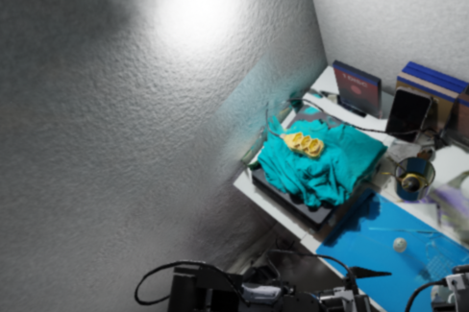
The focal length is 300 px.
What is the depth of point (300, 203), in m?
0.804
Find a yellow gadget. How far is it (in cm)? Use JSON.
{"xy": [310, 145], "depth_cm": 76.2}
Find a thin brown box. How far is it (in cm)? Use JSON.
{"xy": [439, 114], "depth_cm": 69.0}
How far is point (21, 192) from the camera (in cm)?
56.5
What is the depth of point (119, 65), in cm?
54.3
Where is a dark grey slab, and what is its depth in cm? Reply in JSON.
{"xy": [308, 218], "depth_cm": 78.6}
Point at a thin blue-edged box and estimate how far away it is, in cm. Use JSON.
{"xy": [430, 72], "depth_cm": 66.1}
